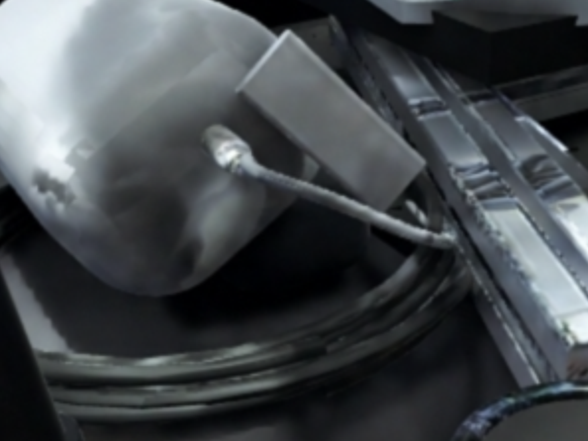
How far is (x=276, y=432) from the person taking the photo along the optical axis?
10.48 inches

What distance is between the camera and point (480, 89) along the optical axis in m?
0.39

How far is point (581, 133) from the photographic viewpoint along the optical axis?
16.86 inches

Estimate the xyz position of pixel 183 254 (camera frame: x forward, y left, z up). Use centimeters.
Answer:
(27.7, 3.3, -1.1)

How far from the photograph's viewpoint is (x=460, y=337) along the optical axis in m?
0.30

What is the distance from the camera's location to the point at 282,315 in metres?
0.32

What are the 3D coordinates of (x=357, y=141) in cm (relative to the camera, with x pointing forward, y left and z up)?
(27.3, -2.0, 2.4)

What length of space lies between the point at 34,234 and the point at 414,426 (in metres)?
0.21

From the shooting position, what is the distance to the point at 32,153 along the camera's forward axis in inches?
10.77

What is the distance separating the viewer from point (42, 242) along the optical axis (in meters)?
0.40

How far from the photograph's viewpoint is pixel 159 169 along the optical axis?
0.27m
